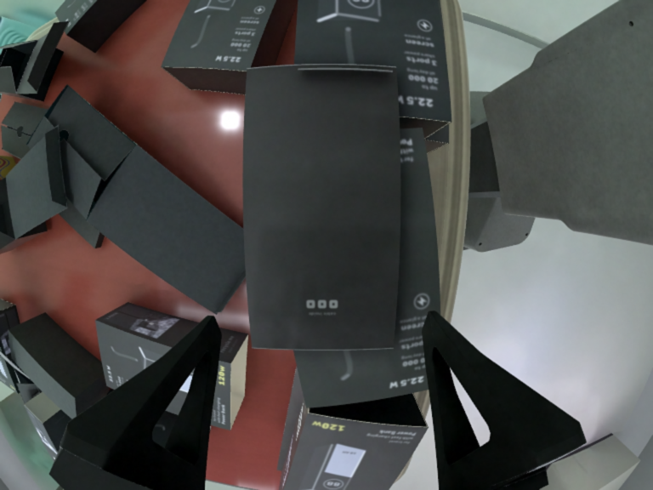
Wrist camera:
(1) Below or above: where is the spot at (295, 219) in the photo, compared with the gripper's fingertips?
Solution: above
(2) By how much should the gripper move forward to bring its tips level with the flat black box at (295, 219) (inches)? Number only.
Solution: 2
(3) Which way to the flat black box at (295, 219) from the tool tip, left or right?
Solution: left
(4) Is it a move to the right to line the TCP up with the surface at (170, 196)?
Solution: nope
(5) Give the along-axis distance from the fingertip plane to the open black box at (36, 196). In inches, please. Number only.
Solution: 5
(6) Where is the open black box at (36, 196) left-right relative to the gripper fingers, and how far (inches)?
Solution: left: 13
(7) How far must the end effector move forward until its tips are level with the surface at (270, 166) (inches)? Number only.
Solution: 3
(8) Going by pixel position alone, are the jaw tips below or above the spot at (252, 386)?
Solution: above
